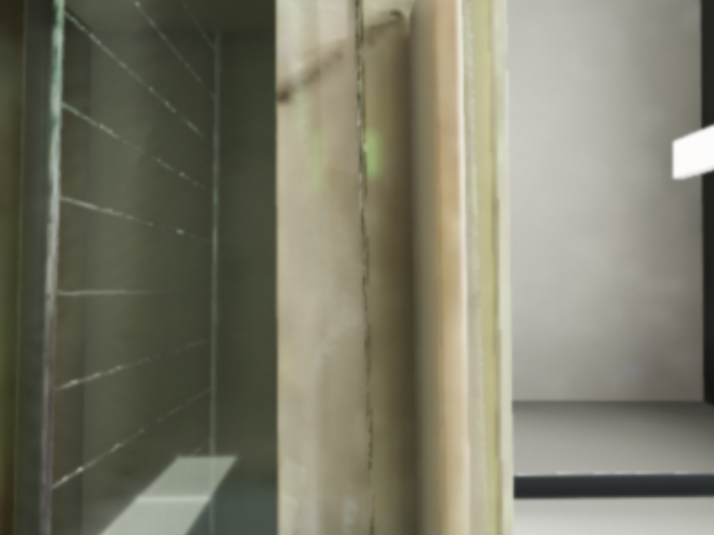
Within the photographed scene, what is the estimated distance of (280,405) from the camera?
12.2cm

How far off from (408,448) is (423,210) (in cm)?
4.5

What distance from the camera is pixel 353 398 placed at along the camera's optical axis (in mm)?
121

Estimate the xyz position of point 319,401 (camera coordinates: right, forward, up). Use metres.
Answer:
(-0.007, 0.121, -0.025)

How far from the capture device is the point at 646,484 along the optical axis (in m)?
0.74

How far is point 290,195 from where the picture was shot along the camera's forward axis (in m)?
0.12

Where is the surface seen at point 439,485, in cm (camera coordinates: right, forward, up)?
(1.2, 9.5, -3.2)

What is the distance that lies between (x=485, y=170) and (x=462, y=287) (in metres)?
0.04

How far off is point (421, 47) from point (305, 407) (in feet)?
0.23

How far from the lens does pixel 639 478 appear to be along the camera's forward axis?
29.31 inches

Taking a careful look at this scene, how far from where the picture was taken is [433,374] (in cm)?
9.9

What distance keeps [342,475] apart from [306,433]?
1.0 centimetres

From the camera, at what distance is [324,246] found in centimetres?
12.2

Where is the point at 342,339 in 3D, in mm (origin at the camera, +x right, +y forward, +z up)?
(-2, 121, -13)

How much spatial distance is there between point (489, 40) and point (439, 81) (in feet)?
0.11

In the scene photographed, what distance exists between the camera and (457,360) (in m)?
0.09

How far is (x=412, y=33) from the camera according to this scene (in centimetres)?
11.7
